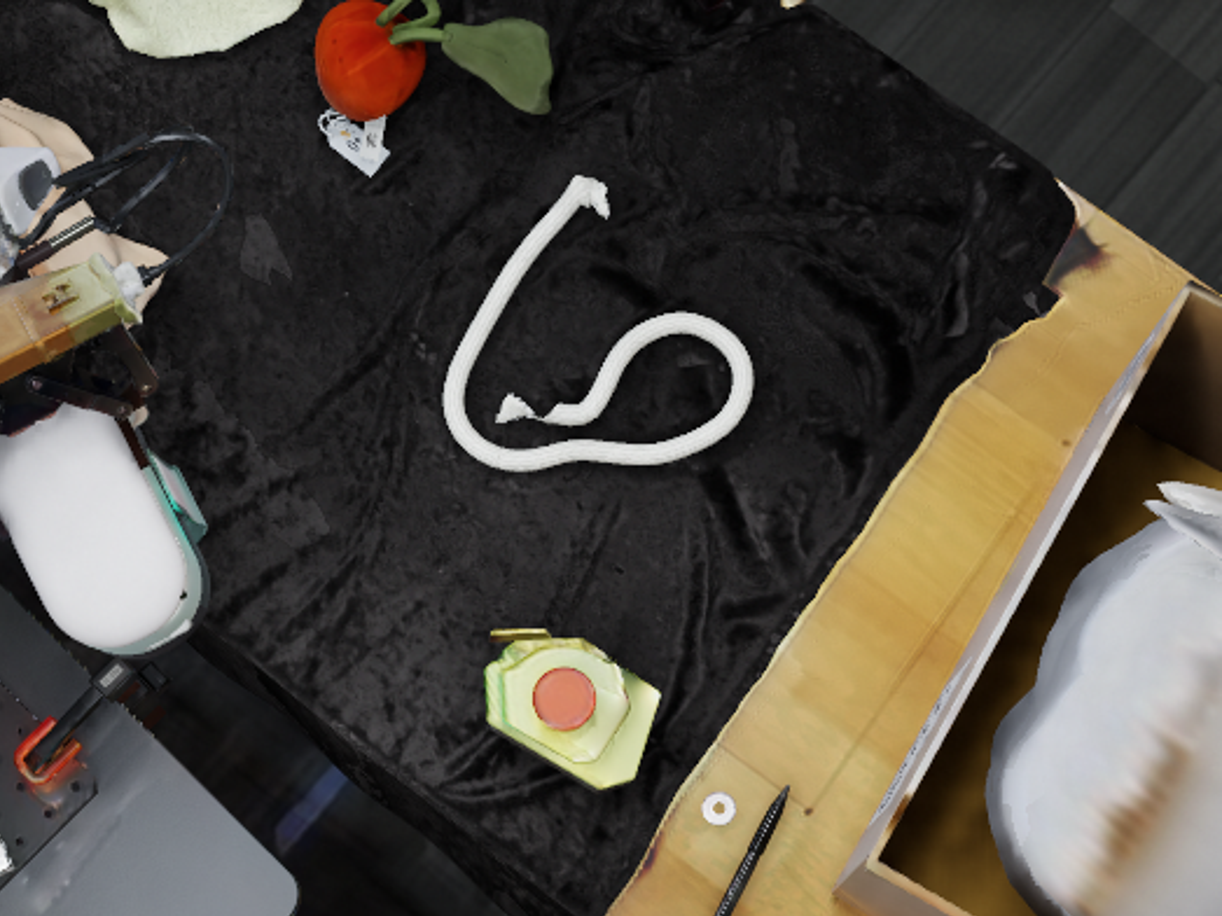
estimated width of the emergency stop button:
0.4 ft
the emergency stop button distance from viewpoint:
6.7 ft
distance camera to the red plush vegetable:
7.1 ft
